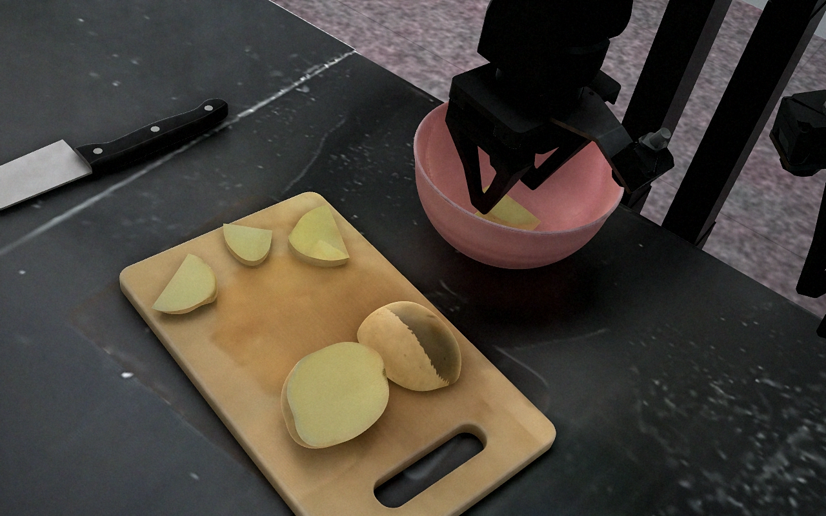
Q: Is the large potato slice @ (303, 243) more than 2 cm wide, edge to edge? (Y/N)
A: Y.
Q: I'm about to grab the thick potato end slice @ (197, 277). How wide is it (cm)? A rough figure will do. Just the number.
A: 3
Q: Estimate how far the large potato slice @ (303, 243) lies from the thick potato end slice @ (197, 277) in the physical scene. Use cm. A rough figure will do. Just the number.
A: 8
